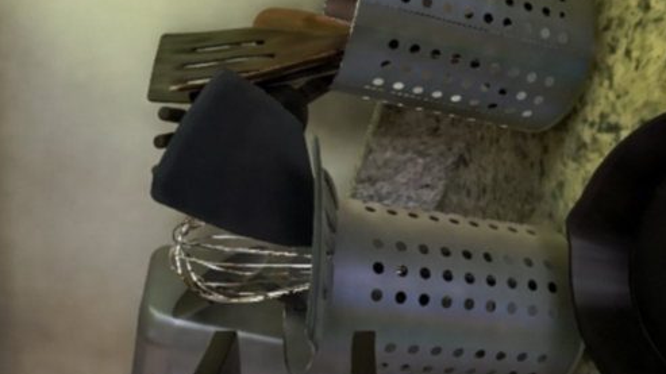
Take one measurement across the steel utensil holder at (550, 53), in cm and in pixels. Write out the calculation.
Actual size ~ 21.4 cm
Edges: (325, 1), (593, 69)
Size in the image = sqrt((593 - 325)**2 + (69 - 1)**2) = 276 px
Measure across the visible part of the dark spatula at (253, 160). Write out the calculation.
Actual size ~ 7.6 cm
Edges: (224, 230), (278, 102)
Size in the image = sqrt((278 - 224)**2 + (230 - 102)**2) = 139 px
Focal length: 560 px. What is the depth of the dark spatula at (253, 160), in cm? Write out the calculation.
Depth = focal length * actual size / size in the image = 560 * 7.6 / 139 = 30.6 cm
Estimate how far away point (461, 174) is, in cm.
57.3
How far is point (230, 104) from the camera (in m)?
0.29
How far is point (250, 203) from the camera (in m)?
0.31
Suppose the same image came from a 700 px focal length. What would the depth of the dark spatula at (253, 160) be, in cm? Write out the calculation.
Depth = focal length * actual size / size in the image = 700 * 7.6 / 139 = 38.3 cm
